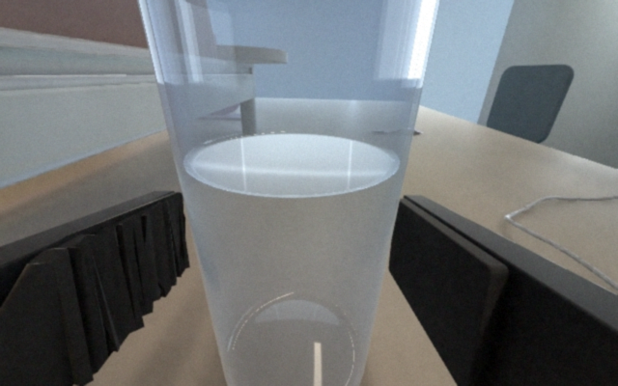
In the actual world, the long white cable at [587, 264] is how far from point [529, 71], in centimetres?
~181.0 centimetres
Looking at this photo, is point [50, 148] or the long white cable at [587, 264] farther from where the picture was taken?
The long white cable at [587, 264]
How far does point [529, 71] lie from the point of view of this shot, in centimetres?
~142.4 centimetres
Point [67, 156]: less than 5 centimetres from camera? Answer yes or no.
No
